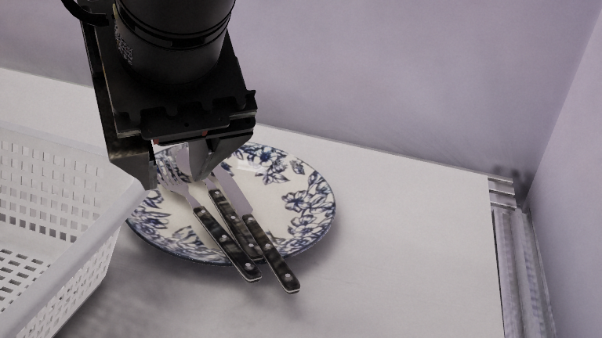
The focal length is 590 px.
**In the actual world, the spoon at (229, 217) is how far from the knife at (259, 235)?
[a] 96 millimeters [b] 60 millimeters [c] 38 millimeters [d] 24 millimeters**
[c] 38 millimeters

**In this picture, how far from the camera is the knife at (259, 235)?
[a] 1106 millimeters [b] 2256 millimeters [c] 543 millimeters [d] 4602 millimeters**
[c] 543 millimeters

**Camera distance of the white plastic basket at (122, 188)?
[a] 984 millimeters [b] 487 millimeters**
[b] 487 millimeters

